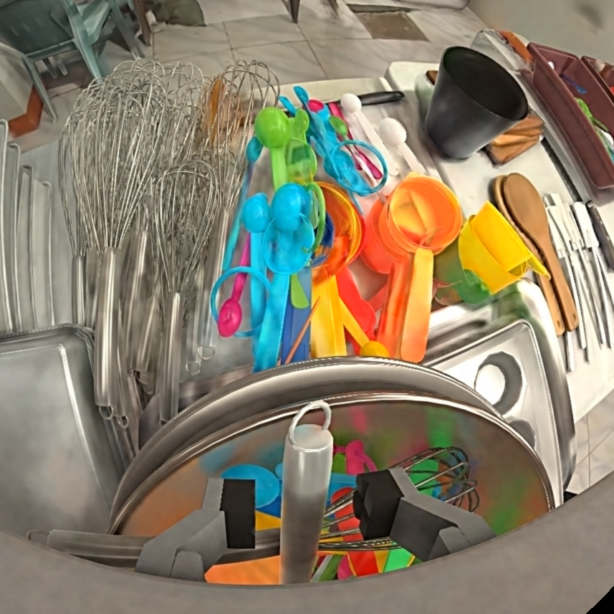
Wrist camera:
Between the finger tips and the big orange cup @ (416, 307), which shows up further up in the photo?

In the photo, the big orange cup @ (416, 307) appears further up.

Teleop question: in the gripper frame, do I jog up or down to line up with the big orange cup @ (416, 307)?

In the gripper's own frame, pointing straight at the big orange cup @ (416, 307) requires the gripper to move up.

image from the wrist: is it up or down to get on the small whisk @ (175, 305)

Go up to aim at the small whisk @ (175, 305).

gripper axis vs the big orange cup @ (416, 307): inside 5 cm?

No.

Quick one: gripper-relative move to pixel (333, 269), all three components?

Move 4.0 cm right, 6.3 cm up and 15.5 cm forward.

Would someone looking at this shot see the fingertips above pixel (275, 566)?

Yes.

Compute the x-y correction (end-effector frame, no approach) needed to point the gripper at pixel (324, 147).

The offset is 4.0 cm right and 16.5 cm up.

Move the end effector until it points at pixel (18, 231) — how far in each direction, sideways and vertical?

27.5 cm left and 9.8 cm up should do it.

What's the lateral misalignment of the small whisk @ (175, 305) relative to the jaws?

Should be 7.8 cm left.

